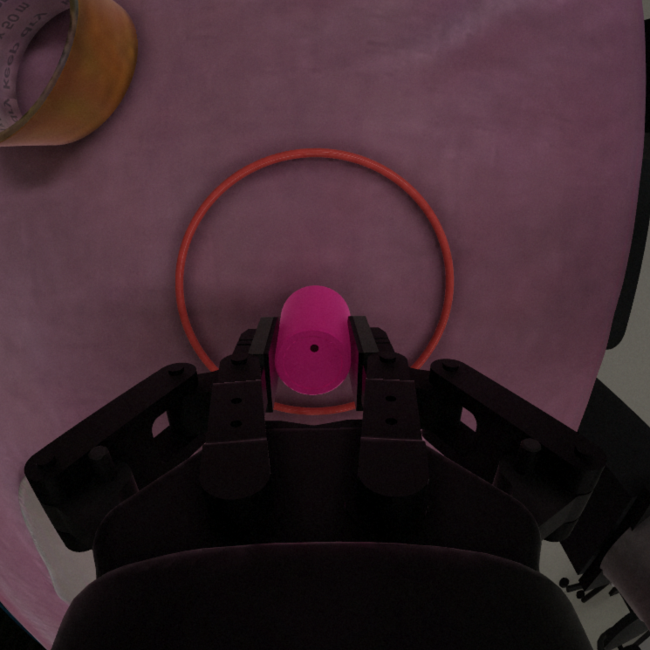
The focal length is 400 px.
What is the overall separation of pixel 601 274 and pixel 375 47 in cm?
18.5

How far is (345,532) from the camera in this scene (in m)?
0.06

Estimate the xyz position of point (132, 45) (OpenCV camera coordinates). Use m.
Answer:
(-0.092, -0.134, 0.144)

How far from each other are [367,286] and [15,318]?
219mm

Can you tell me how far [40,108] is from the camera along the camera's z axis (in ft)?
0.36

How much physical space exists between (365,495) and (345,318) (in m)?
0.11

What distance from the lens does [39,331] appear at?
0.20 meters

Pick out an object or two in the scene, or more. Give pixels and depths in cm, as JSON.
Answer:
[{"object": "pink cup", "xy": [311, 355], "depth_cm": 14.0}]

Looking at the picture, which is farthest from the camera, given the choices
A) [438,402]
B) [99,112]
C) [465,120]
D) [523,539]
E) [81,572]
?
[81,572]

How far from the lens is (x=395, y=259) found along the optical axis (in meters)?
0.20

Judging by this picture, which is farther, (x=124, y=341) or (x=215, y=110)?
(x=124, y=341)

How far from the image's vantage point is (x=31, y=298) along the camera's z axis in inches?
7.75

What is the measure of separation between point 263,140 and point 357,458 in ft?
0.51

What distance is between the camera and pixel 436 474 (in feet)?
0.24

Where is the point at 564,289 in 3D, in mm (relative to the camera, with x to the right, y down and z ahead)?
(143, -23, 209)

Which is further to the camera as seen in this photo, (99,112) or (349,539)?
(99,112)

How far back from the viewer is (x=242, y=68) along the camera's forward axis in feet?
0.53

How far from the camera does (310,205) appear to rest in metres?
0.19
